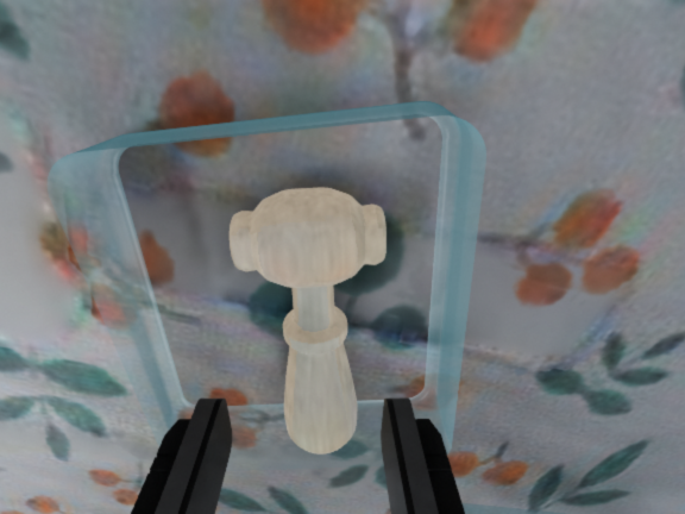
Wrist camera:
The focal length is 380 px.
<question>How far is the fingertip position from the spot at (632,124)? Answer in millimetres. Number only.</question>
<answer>138</answer>
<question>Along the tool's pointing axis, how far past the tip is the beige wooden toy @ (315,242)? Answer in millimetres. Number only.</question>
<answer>22</answer>
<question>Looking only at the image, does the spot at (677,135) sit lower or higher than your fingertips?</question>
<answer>higher</answer>
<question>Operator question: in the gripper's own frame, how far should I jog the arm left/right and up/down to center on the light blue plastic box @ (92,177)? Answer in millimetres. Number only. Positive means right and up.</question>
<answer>(-67, 61)</answer>
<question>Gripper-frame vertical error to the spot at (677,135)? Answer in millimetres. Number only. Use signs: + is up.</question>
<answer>73</answer>
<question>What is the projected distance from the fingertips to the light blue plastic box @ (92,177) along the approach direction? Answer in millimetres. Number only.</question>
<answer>44</answer>
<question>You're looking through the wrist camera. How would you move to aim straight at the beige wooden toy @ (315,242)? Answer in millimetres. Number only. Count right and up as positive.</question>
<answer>(3, 50)</answer>
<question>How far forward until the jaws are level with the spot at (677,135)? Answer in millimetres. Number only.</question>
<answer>52</answer>
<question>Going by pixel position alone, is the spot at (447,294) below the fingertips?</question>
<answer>no</answer>
